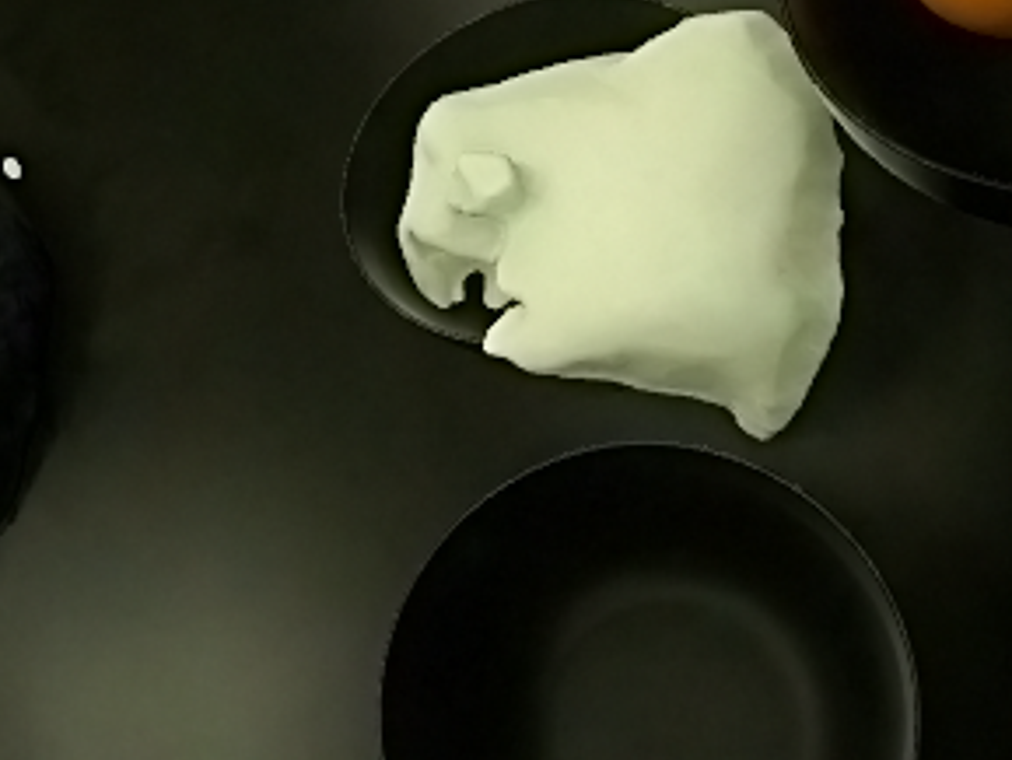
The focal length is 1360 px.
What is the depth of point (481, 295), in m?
0.595
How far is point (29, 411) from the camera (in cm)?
66.3
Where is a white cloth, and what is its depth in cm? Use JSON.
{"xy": [730, 218], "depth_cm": 47.9}
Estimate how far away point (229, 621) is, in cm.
57.8
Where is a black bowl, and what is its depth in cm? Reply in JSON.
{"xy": [565, 747], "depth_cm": 48.8}
